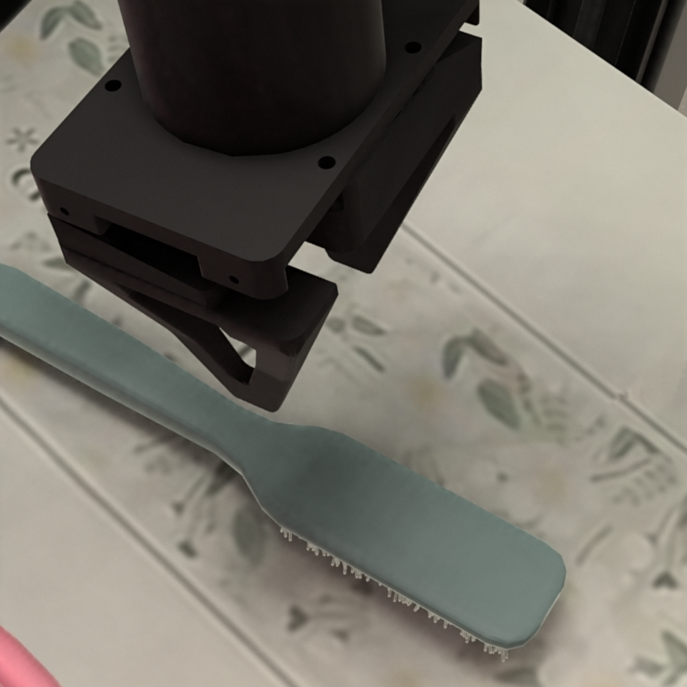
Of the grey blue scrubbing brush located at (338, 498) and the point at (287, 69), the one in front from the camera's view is the point at (287, 69).
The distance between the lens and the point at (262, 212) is 308 mm.
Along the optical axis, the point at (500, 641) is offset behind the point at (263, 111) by 114 mm.
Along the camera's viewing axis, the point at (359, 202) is 326 mm out.
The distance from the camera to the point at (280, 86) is 303 mm.
